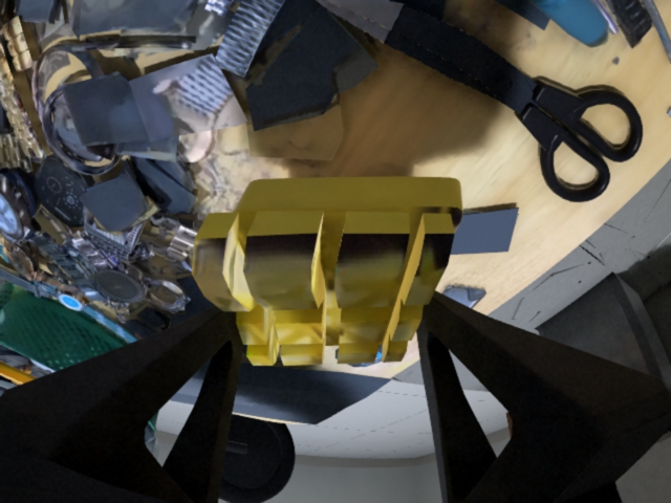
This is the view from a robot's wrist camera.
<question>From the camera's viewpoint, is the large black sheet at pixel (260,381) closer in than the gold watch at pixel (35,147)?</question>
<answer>no</answer>
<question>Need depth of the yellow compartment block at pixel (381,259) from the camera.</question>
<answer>0.074 m</answer>
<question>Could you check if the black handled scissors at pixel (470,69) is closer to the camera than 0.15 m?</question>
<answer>yes</answer>
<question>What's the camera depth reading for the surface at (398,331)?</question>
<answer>0.101 m</answer>
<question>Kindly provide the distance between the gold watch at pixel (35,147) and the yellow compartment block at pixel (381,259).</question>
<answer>0.174 m</answer>
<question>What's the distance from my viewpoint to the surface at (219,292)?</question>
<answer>0.076 m</answer>
